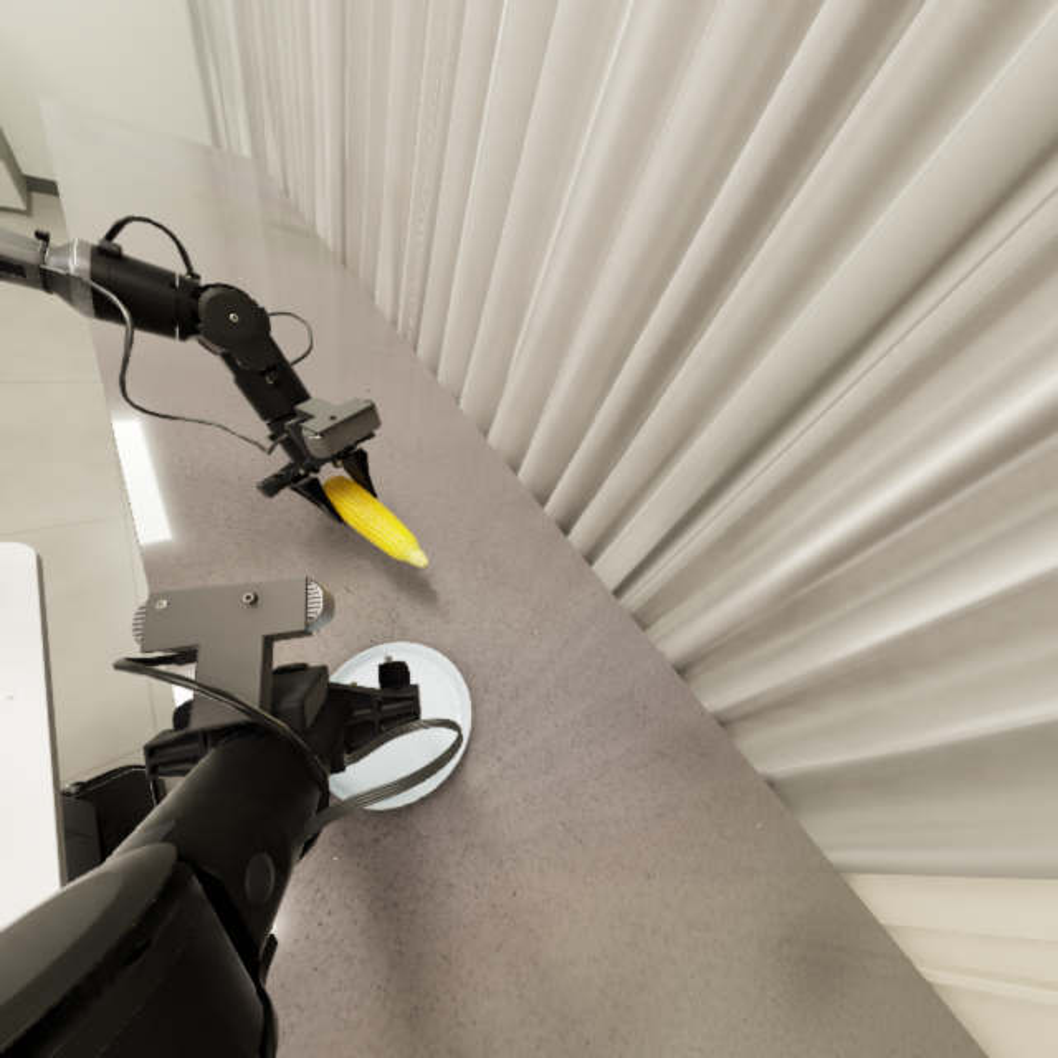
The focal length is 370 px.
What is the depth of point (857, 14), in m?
0.313
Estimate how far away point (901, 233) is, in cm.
31.6
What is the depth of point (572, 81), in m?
0.527
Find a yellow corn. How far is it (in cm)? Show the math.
Location: (359, 518)
Edges: (325, 481), (426, 565)
Span in pixels = √((426 - 325)² + (565 - 481)²) = 131 px
True span ≈ 16.4 cm
Distance = focal length × true span / span in pixels = 370 × 16.4 / 131 = 46.3 cm
